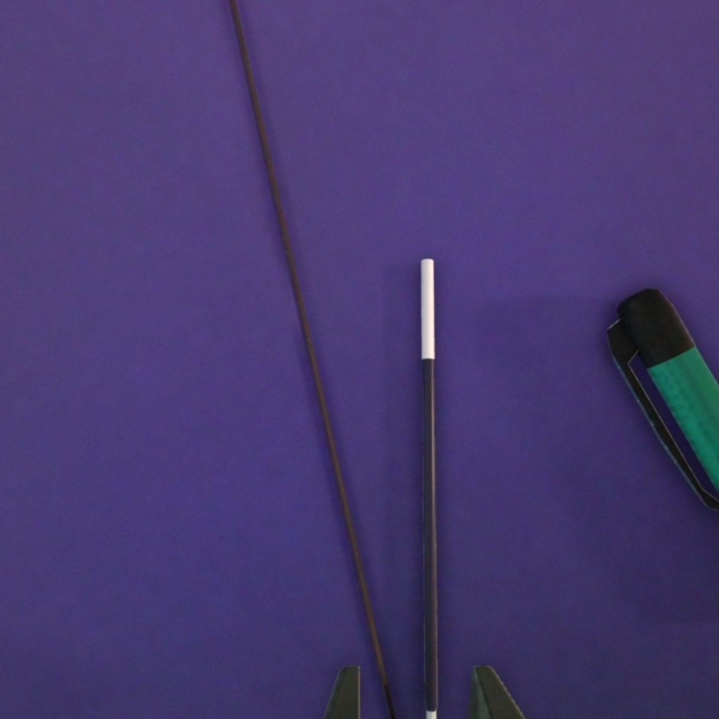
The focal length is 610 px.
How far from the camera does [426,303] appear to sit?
144 mm

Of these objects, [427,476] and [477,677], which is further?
[427,476]

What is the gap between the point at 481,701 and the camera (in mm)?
101

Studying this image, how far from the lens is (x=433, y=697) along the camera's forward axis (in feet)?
0.427

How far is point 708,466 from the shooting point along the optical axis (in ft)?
0.441

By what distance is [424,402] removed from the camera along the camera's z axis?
0.461 ft

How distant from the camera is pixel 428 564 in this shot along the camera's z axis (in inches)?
5.29

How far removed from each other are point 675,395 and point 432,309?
0.057 meters

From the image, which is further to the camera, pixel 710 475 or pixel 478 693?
pixel 710 475

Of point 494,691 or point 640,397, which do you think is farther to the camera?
point 640,397

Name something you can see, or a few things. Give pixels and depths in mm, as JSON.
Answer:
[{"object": "green pen barrel", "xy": [662, 342], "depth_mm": 134}, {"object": "thin dark ink refill", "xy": [431, 523], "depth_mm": 136}]

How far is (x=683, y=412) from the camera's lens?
5.30 inches

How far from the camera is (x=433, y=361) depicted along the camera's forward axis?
142mm

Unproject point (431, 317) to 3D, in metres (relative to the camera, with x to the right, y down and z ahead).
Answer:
(0.017, -0.010, 0.143)

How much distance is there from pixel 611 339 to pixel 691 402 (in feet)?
0.070

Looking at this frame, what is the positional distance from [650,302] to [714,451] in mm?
35

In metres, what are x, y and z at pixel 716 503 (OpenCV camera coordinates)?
(0.079, 0.032, 0.134)
